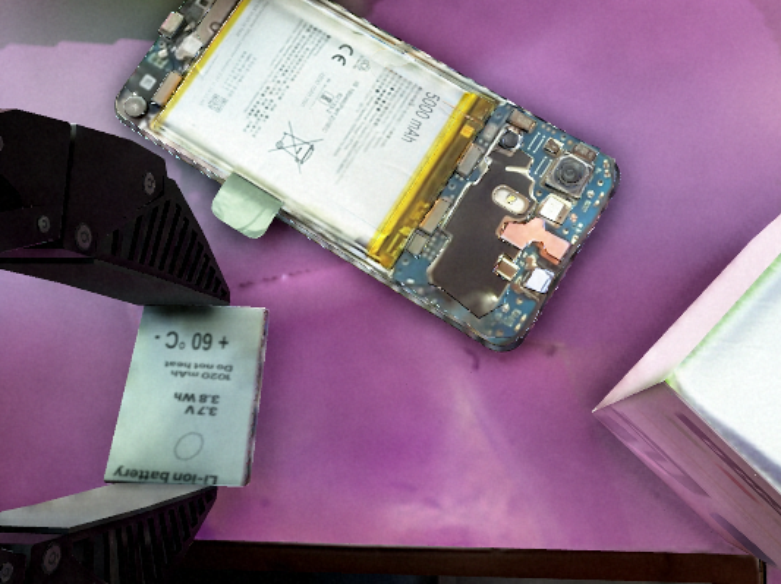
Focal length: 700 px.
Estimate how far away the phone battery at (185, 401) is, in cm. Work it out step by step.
Physical span ~ 4.9 cm
Edge pixels: (176, 484), (197, 305)
Apparent span = sqrt((197 - 176)**2 + (484 - 305)**2) = 180 px
Distance from the camera = focal length * physical span / apparent span = 700 * 4.9 / 180 = 19.1 cm
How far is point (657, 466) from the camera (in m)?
0.200
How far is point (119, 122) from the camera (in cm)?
24.6
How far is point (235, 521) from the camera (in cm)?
22.3
